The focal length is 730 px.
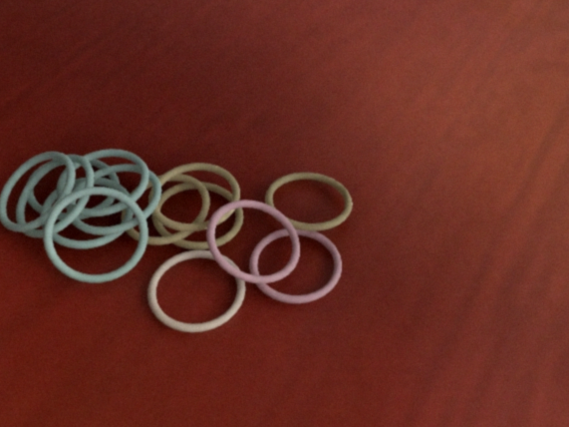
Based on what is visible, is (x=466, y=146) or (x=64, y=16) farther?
(x=64, y=16)

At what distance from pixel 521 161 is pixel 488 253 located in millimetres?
36

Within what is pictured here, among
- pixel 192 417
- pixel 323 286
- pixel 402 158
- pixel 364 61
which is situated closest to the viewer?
pixel 192 417

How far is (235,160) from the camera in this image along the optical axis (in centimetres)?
18.4

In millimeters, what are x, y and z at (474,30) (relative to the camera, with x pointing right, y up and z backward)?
(61, 58, -231)

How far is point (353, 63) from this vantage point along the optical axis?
8.45 inches

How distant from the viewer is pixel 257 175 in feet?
0.59

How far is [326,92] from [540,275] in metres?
0.08

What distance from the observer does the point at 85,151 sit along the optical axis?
0.597 feet

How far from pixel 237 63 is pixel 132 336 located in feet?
0.31

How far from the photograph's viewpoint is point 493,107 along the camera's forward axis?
20.5 cm

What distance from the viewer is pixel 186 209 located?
0.17 meters

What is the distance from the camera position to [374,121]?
197 millimetres

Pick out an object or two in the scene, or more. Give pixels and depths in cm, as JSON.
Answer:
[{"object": "light blue hair tie", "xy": [126, 266], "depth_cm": 15.4}, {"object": "pale hair tie", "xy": [152, 286], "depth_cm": 15.3}, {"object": "pale yellow ring", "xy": [348, 208], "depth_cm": 16.9}, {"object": "pink hair tie", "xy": [234, 272], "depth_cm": 15.2}]

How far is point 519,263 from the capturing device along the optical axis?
0.17m

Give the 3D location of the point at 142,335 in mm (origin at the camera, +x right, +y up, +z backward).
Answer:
(-28, -24, -148)

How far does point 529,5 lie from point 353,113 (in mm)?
90

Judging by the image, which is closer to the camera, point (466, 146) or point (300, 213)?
point (300, 213)
